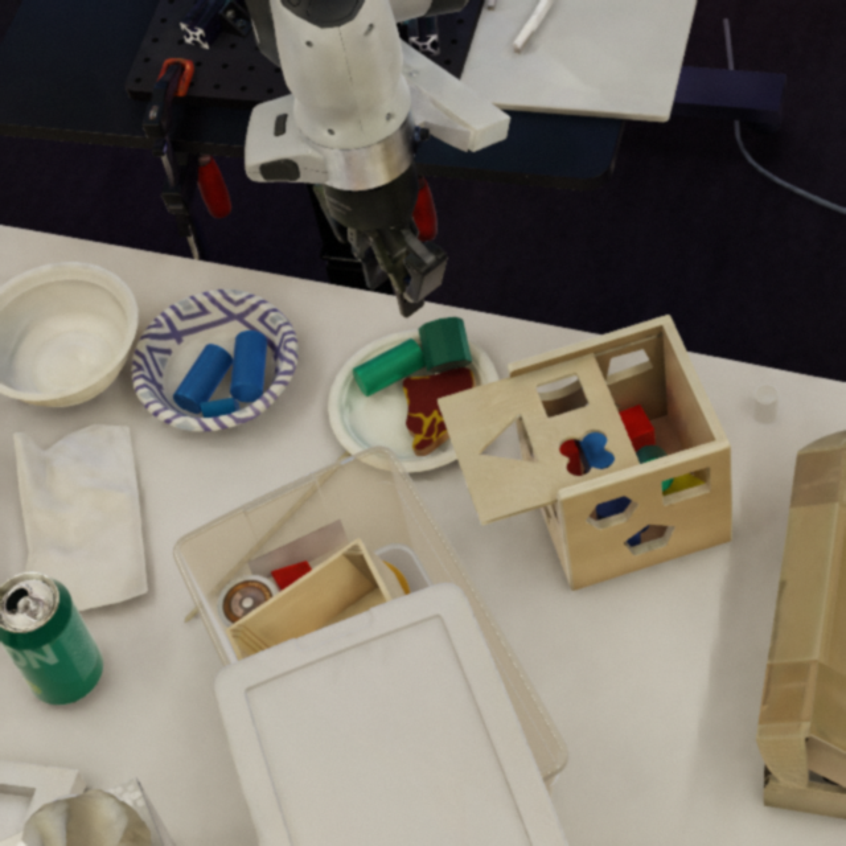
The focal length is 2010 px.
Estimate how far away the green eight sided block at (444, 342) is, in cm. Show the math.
True size ≈ 4.7 cm
Endpoints: (439, 318), (450, 369)
Size in pixels = √((450 - 439)² + (369 - 318)²) = 52 px
Distance = focal length × true size / size in pixels = 2010 × 4.7 / 52 = 181.7 cm
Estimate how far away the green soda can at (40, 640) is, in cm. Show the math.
True size ≈ 6.5 cm
Endpoints: (9, 658), (83, 618)
Size in pixels = √((83 - 9)² + (658 - 618)²) = 84 px
Distance = focal length × true size / size in pixels = 2010 × 6.5 / 84 = 155.5 cm
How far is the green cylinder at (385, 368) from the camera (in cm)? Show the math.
True size ≈ 6.4 cm
Endpoints: (356, 384), (421, 350)
Size in pixels = √((421 - 356)² + (384 - 350)²) = 73 px
Distance = focal length × true size / size in pixels = 2010 × 6.4 / 73 = 176.2 cm
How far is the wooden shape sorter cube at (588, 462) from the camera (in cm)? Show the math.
True size ≈ 20.0 cm
Endpoints: (472, 499), (718, 421)
Size in pixels = √((718 - 472)² + (499 - 421)²) = 258 px
Distance = focal length × true size / size in pixels = 2010 × 20.0 / 258 = 155.8 cm
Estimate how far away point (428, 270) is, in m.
1.57
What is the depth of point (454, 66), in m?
1.78
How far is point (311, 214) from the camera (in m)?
2.92
